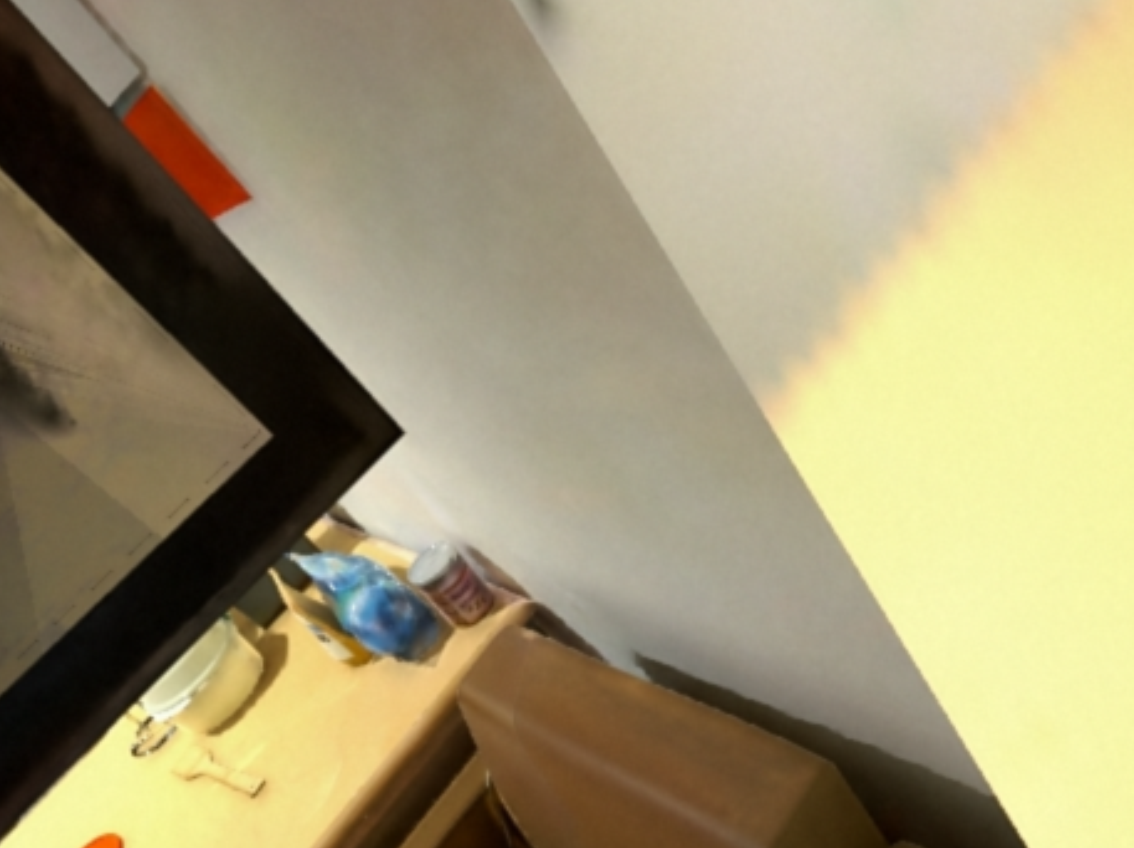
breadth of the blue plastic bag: 0.1 m
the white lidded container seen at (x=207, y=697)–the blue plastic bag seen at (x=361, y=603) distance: 0.4 m
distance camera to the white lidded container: 1.7 m
